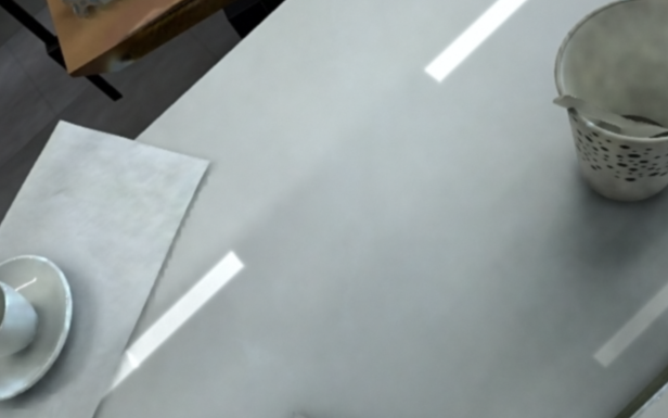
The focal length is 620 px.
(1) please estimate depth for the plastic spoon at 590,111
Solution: 336 millimetres
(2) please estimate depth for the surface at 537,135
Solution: 447 millimetres
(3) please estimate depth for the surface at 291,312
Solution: 456 millimetres
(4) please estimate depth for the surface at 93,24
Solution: 855 millimetres
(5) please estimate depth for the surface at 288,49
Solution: 550 millimetres
